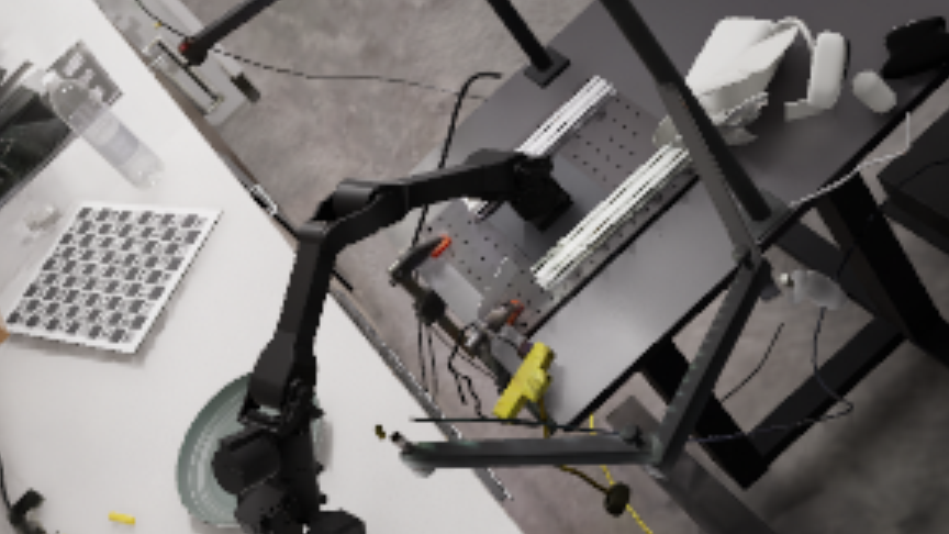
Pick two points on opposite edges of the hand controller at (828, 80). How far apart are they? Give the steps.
Actual size ≈ 9.5 cm
Edges: (824, 108), (835, 33)
Size in pixels = √((835 - 824)² + (108 - 33)²) = 76 px
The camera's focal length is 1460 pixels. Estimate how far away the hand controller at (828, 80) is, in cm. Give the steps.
Distance from the camera = focal length × actual size / size in pixels = 1460 × 9.5 / 76 = 182.5 cm
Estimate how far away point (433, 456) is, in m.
1.483
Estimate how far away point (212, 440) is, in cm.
216.0
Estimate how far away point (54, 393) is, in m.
2.470
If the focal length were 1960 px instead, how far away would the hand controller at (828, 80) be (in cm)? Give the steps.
Distance from the camera = focal length × actual size / size in pixels = 1960 × 9.5 / 76 = 245.0 cm
